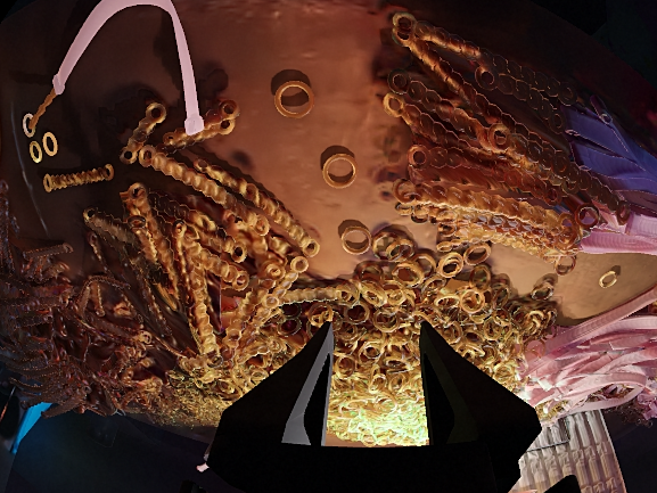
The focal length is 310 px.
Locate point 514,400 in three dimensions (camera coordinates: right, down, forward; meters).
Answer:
(0.051, 0.042, 0.066)

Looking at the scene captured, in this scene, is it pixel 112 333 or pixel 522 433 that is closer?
pixel 522 433

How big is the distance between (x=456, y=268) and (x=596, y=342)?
279mm

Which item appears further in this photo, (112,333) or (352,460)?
(112,333)

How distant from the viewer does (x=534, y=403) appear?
0.333m

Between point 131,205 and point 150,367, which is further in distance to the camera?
point 150,367

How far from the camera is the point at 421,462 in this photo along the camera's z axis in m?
0.055

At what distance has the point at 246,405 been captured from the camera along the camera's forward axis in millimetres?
75

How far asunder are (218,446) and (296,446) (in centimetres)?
2.1

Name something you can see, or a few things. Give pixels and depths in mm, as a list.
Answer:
- chain (145,207): 245 mm
- pink strap (194,120): 197 mm

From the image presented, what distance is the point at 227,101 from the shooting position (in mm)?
204

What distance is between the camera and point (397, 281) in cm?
28.8

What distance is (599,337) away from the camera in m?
0.306

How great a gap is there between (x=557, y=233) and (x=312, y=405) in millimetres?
195

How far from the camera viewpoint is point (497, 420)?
0.060 meters

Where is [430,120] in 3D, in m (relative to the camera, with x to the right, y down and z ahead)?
(0.067, -0.087, 0.188)

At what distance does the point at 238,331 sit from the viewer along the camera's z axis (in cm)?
30.5

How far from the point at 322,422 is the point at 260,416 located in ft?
0.174
